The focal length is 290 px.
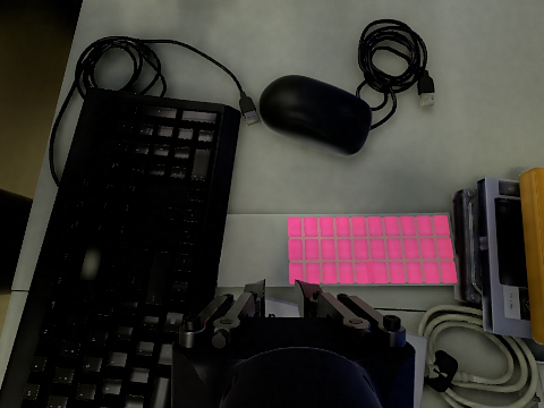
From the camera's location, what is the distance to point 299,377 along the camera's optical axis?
0.071 meters

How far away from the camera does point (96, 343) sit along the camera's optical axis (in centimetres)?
22.7

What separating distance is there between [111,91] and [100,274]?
17.6 centimetres

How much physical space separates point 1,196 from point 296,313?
34.4 cm

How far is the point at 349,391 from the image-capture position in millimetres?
70

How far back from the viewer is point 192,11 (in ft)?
1.087

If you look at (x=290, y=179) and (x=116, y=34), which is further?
(x=116, y=34)

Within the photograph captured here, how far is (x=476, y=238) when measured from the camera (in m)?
0.256

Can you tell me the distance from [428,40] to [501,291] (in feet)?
0.889

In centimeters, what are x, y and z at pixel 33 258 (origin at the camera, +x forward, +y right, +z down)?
(26.4, -21.9, 5.0)

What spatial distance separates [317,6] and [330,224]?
25.6 centimetres

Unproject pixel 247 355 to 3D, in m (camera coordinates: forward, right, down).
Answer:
(0.103, -0.009, 0.054)

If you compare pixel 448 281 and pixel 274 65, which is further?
pixel 274 65

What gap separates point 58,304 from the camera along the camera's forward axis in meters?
0.231

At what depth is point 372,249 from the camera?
0.268m

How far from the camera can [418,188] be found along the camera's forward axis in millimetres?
287

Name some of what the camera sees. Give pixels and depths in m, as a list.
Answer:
- black coiled usb cable (424,82): 0.300 m
- white coiled cable (438,371): 0.233 m
- black computer mouse (320,118): 0.265 m
- drive caddy (509,283): 0.246 m

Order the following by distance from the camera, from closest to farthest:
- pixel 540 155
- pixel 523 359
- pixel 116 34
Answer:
pixel 523 359 → pixel 540 155 → pixel 116 34
